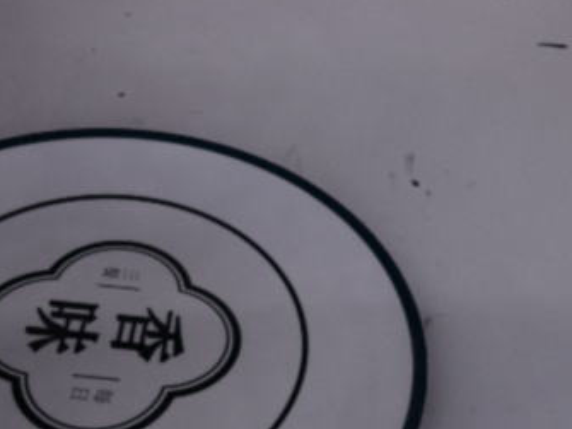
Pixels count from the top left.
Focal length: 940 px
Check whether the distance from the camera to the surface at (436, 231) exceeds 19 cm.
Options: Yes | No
Yes
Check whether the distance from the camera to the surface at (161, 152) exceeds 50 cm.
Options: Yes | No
No
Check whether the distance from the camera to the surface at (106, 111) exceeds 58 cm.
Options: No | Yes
No
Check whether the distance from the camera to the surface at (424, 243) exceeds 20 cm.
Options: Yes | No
Yes
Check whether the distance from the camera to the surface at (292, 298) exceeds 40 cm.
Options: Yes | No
No
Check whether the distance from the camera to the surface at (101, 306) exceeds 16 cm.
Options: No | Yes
Yes
